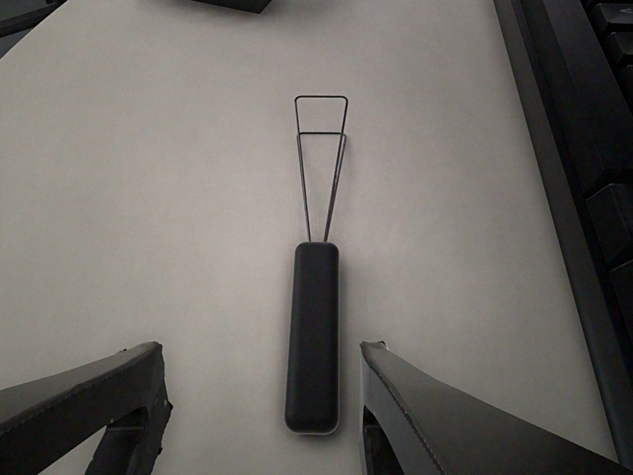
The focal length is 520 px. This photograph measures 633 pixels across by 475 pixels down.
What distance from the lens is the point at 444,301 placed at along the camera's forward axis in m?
0.146

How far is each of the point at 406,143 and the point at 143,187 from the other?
0.093 metres

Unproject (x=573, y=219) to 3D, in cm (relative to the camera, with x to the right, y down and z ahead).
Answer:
(7.3, -0.5, 14.7)

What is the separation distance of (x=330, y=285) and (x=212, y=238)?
44 mm

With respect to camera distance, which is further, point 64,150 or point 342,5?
point 342,5

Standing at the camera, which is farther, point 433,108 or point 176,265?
point 433,108

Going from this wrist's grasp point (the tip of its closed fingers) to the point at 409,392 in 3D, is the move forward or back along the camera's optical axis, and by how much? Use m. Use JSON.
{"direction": "back", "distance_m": 0.039}

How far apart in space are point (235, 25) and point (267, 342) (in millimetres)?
160

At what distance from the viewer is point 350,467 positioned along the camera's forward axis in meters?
0.119

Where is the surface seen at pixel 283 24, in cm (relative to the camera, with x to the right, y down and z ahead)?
(-1.5, -9.7, 23.6)

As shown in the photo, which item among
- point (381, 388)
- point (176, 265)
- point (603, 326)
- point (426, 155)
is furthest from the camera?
point (426, 155)

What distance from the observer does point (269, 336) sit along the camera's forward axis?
14.0cm

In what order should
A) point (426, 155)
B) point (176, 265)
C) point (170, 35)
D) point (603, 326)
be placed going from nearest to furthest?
point (603, 326), point (176, 265), point (426, 155), point (170, 35)

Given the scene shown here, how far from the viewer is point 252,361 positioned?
0.446 feet

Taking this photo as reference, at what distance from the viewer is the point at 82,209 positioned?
6.67 inches

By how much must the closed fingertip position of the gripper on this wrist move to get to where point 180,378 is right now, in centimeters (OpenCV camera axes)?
(-2.4, 0.9, 2.7)

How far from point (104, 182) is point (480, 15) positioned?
18.0 centimetres

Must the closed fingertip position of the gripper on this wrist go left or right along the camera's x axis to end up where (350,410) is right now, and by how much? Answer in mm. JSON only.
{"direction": "right", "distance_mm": 19}

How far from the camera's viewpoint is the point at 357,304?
146 mm

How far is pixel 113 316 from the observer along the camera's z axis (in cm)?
14.5

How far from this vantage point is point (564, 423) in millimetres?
125

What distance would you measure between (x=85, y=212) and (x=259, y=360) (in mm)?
79

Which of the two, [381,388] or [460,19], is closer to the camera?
[381,388]

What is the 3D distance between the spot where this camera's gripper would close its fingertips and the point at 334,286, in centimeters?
3.9

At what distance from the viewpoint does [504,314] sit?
0.469ft

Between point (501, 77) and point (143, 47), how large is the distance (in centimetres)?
15.3

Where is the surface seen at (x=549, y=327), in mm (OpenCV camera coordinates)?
(63, 24, 140)
